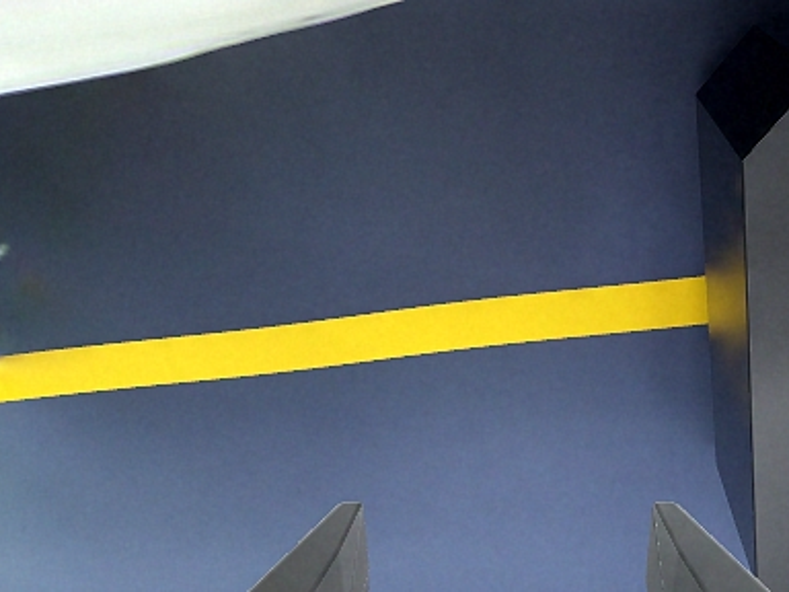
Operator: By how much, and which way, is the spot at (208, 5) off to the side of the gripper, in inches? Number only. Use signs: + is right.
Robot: -2.7
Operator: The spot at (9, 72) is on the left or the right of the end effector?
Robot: left
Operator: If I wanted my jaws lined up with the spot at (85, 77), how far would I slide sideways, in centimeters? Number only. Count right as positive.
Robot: -11.9
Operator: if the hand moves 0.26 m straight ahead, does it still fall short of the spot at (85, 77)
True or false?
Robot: false
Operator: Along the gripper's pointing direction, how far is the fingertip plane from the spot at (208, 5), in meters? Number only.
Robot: 0.118
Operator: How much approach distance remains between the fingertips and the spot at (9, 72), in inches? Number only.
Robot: 5.8
